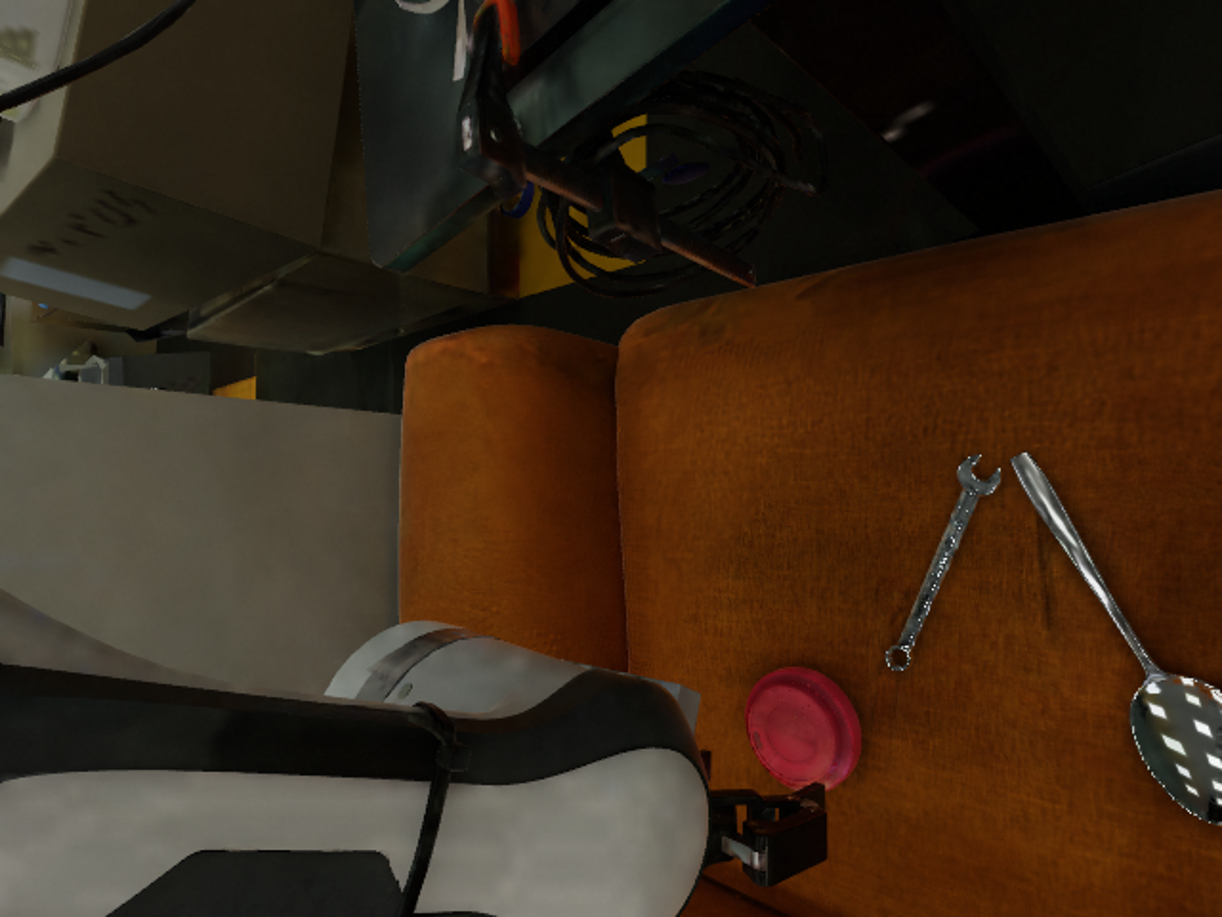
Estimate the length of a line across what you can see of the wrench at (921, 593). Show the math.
Real size ≈ 15.4 cm
Endpoints: (888, 662), (978, 477)
Apparent size = √((978 − 888)² + (662 − 477)²) = 206 px
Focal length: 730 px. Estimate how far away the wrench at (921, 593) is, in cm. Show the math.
Distance = focal length × real size / apparent size = 730 × 15.4 / 206 = 54.6 cm
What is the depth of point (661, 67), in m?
0.330
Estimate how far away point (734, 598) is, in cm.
64.3
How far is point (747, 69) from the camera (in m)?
1.190
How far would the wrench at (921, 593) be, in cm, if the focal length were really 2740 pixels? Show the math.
Distance = focal length × real size / apparent size = 2740 × 15.4 / 206 = 204.8 cm
